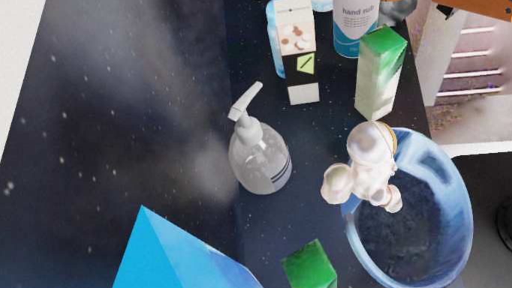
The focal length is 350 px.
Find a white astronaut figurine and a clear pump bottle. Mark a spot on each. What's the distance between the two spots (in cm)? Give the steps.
White astronaut figurine: at (372, 179), depth: about 27.2 cm
Clear pump bottle: at (263, 169), depth: about 43.9 cm
Offset in the image plane: about 9.6 cm
Depth offset = 43.9 - 27.2 = 16.7 cm
Straight-line distance = sqrt(offset in the image plane^2 + depth offset^2) = sqrt(9.6^2 + 16.7^2) = 19.3 cm
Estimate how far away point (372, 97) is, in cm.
48.6
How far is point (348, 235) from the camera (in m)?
0.321
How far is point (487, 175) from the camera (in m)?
1.001
